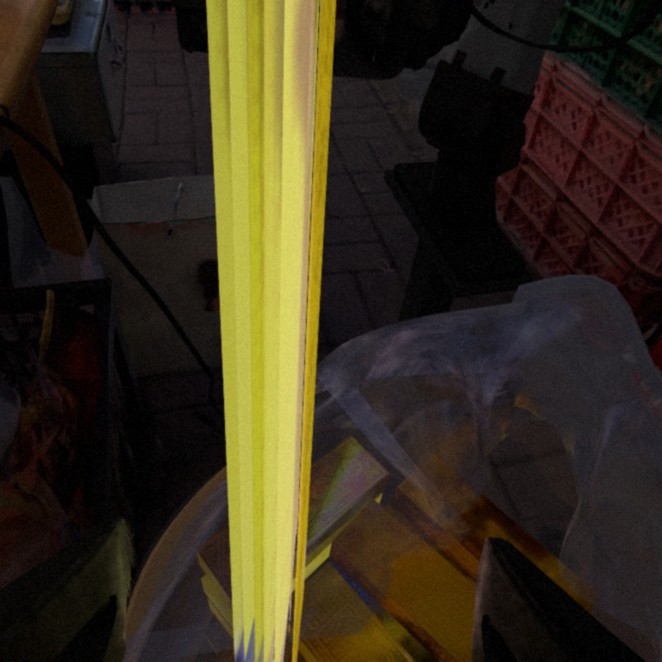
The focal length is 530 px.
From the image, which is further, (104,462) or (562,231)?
(562,231)

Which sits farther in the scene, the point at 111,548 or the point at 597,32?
the point at 597,32

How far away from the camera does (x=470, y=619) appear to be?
45.8 cm

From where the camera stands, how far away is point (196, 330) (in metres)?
0.855

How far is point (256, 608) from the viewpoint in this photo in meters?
0.144

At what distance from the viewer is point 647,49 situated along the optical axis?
2.460ft

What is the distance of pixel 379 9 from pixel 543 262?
966mm

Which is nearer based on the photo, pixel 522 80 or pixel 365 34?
pixel 365 34

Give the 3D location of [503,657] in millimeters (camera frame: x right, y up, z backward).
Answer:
(27, -51, -84)

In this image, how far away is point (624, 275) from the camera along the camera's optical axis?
2.843 feet

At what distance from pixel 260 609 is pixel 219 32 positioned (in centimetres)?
14.6

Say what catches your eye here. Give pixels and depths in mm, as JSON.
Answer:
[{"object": "black cable", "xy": [131, 268], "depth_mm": 529}]

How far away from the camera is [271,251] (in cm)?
10.2

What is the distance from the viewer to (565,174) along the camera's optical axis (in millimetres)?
958

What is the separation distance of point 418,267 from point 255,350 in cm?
52.4

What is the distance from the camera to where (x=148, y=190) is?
716mm

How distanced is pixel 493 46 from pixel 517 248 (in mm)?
777

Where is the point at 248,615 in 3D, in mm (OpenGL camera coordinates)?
(-24, -83, -154)
